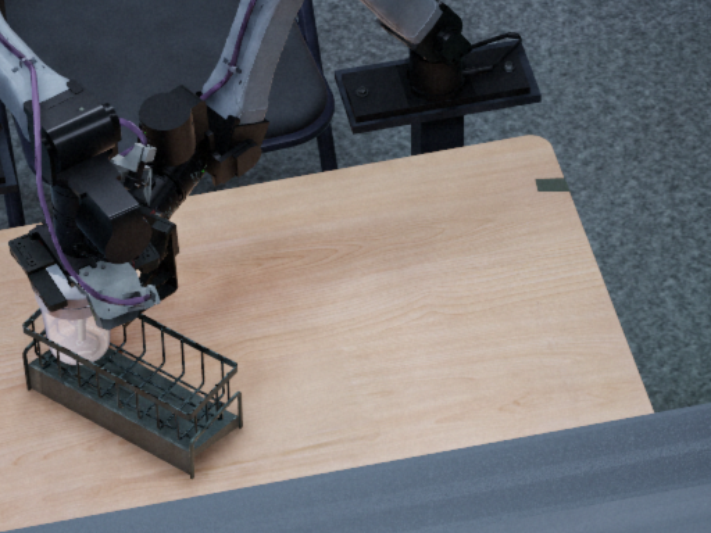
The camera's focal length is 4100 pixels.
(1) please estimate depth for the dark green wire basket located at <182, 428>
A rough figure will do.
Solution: Roughly 4.4 meters
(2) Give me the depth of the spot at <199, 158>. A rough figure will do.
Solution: Roughly 4.5 meters
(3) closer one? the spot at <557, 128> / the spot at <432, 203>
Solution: The spot at <432, 203>
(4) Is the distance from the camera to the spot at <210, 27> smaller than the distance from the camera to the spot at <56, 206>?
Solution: No
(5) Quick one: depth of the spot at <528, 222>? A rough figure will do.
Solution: Roughly 4.7 meters
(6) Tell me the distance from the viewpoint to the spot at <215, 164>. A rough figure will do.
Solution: Roughly 4.5 meters
